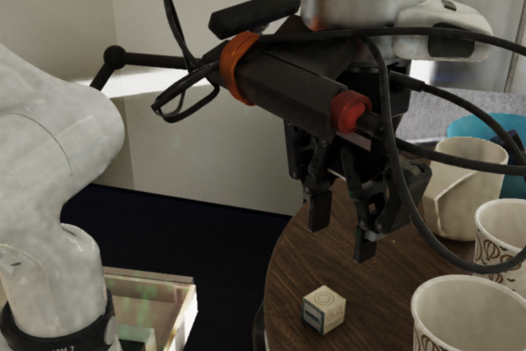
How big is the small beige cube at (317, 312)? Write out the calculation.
Real size: about 4.6 cm
Edge pixels: (303, 322), (342, 296)
Size in the image = sqrt((342 - 303)^2 + (322 - 296)^2) = 47 px
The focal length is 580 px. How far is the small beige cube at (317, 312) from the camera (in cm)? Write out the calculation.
Depth = focal length * real size / size in the image = 580 * 4.6 / 47 = 56.8 cm
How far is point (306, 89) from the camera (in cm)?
35.0
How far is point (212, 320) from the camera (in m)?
2.065
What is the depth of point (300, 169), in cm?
51.4
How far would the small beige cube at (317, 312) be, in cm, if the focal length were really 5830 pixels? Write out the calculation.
Depth = focal length * real size / size in the image = 5830 * 4.6 / 47 = 570.6 cm
